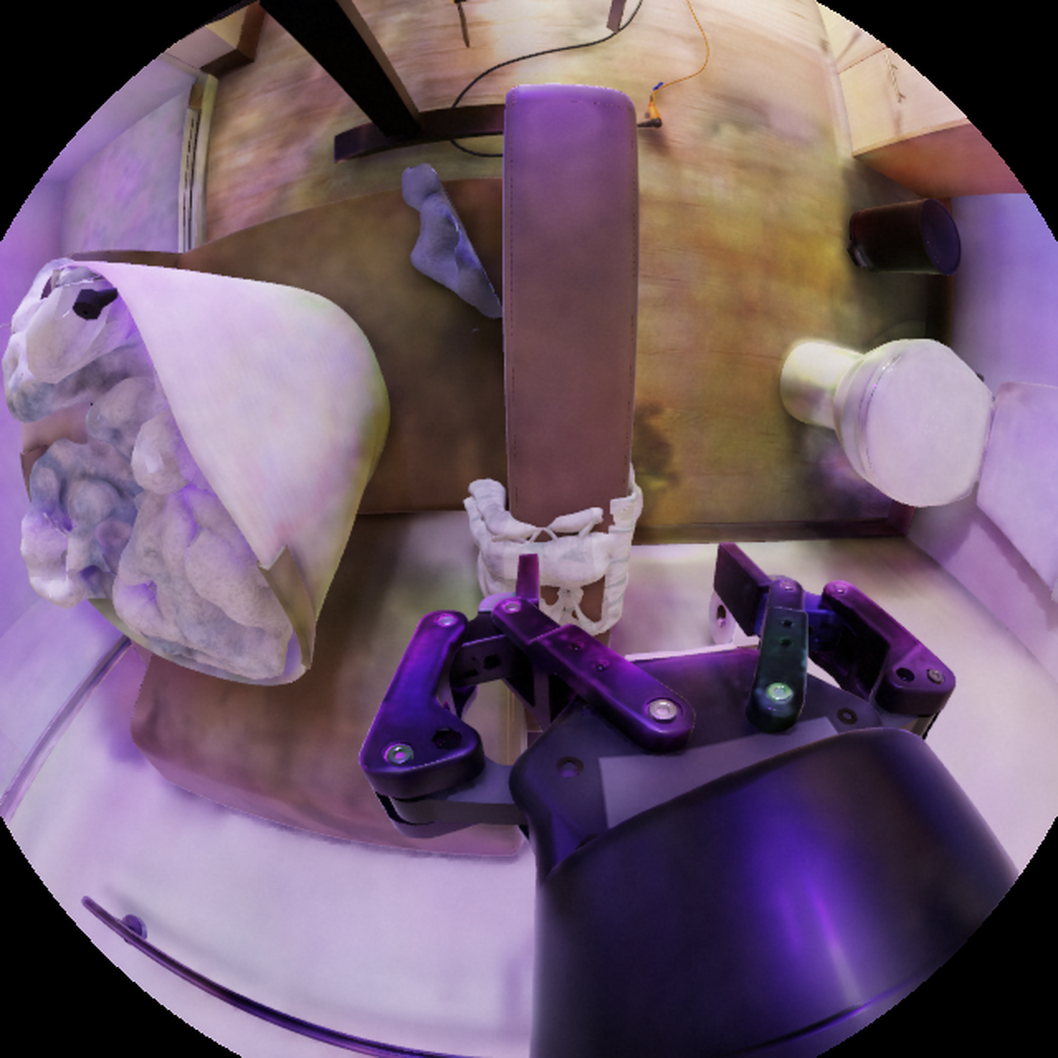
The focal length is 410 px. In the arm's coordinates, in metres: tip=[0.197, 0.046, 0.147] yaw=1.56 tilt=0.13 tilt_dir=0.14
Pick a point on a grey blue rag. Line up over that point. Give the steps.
Grey blue rag: at (433, 255)
Going straight down, the gripper lands at: (578, 444)
Offset right in the image ≈ -0.138 m
Offset up in the image ≈ 0.197 m
Image right, in the arm's axes = (cos(yaw), sin(yaw)) = (cos(1.56), sin(1.56)) = (0.011, 1.000)
Image up, in the arm's axes = (-sin(yaw), cos(yaw)) = (-1.000, 0.011)
Move = offset right × image right + offset up × image up = -0.138 × (0.011, 1.000) + 0.197 × (-1.000, 0.011) = (-0.199, -0.136) m
New position = tip + move = (0.197, 0.046) + (-0.199, -0.136) = (-0.002, -0.090) m
Distance to move = √((-0.199)² + (-0.136)²) = 0.241 m
Lined up to begin with (within 0.02 m)? 0.241 ≥ 0.02, so no
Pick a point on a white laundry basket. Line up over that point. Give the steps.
White laundry basket: at (268, 410)
Going straight down, the gripper lands at: (578, 444)
Offset right in the image ≈ -0.243 m
Offset up in the image ≈ 0.061 m
Image right, in the arm's axes = (cos(yaw), sin(yaw)) = (cos(1.56), sin(1.56)) = (0.011, 1.000)
Image up, in the arm's axes = (-sin(yaw), cos(yaw)) = (-1.000, 0.011)
Move = offset right × image right + offset up × image up = -0.243 × (0.011, 1.000) + 0.061 × (-1.000, 0.011) = (-0.064, -0.242) m
New position = tip + move = (0.197, 0.046) + (-0.064, -0.242) = (0.133, -0.196) m
Distance to move = √((-0.064)² + (-0.242)²) = 0.250 m
Lined up to begin with (within 0.02 m)? 0.250 ≥ 0.02, so no
